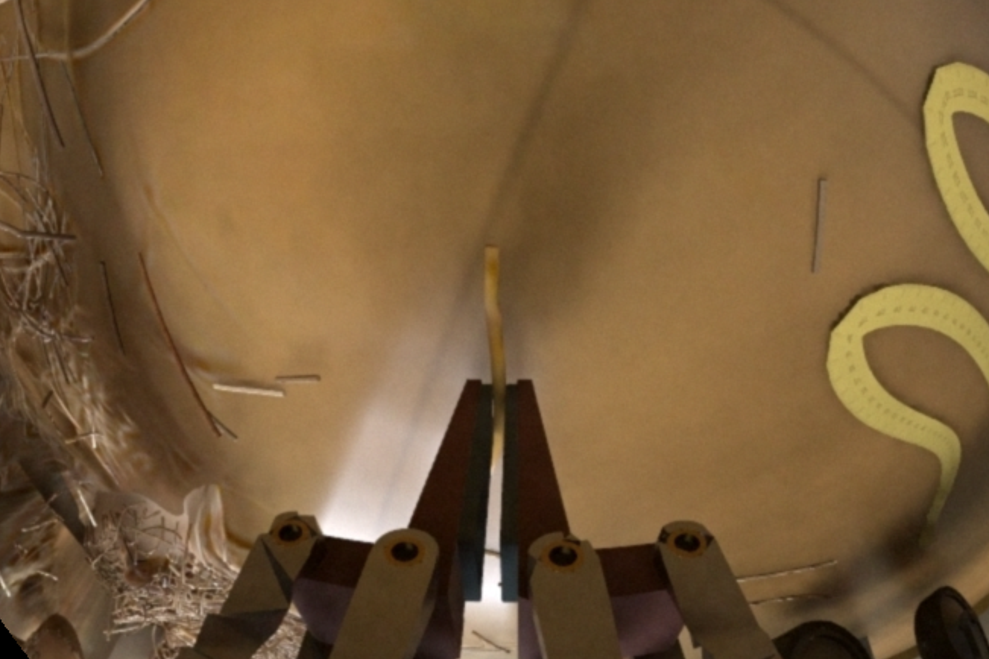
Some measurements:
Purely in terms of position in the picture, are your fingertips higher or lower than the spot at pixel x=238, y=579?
higher
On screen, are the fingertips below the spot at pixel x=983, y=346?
yes
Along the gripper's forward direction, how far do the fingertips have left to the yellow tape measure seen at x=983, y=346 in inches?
0.2
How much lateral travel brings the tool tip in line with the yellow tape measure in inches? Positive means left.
-9.7
